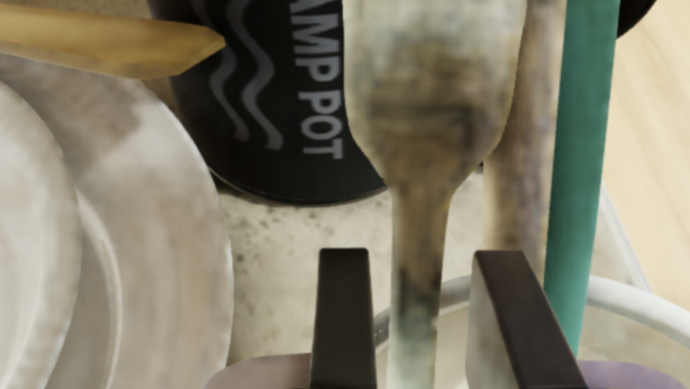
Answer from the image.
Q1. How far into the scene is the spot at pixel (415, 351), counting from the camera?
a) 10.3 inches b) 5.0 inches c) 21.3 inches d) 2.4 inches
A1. b

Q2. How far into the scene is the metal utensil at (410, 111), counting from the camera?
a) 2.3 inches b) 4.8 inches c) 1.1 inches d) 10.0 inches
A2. b

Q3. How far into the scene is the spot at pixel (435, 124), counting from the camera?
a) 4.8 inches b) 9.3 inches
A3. a

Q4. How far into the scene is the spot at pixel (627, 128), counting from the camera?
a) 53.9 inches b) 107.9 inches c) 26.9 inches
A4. a

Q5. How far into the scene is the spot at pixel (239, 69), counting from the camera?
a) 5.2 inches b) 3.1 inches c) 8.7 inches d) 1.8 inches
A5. c

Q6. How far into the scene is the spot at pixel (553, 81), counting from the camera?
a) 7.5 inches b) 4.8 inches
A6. b

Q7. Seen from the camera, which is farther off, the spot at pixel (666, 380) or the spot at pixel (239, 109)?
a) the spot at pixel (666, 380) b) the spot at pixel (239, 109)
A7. b

